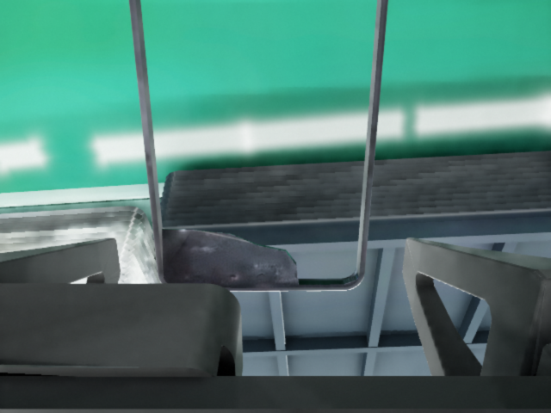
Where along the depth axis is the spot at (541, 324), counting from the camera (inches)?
About 3.5 in

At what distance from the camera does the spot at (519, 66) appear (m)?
About 0.384 m

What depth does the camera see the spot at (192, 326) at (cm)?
About 7.2 cm

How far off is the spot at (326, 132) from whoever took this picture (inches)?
About 16.9 in

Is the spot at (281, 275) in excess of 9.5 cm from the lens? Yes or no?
Yes

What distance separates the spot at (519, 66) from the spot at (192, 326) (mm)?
About 398 mm

